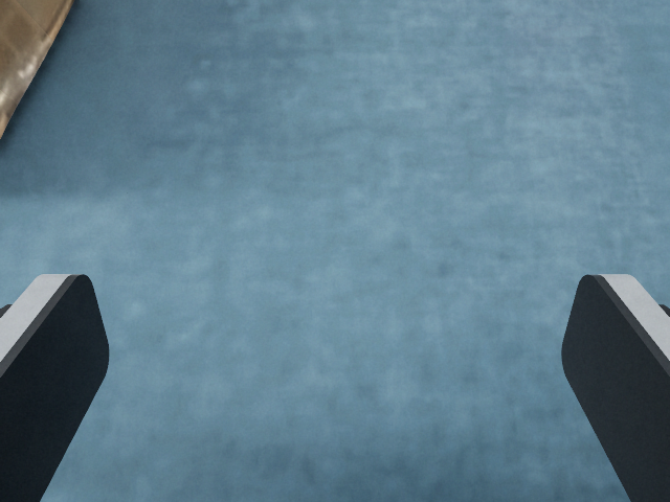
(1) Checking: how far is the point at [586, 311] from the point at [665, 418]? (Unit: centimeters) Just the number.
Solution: 2.5
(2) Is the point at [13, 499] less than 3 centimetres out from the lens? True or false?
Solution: false
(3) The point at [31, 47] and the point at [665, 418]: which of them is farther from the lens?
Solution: point at [31, 47]
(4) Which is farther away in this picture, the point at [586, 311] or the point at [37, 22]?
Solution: point at [37, 22]
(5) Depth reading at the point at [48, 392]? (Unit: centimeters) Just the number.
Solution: 8.1
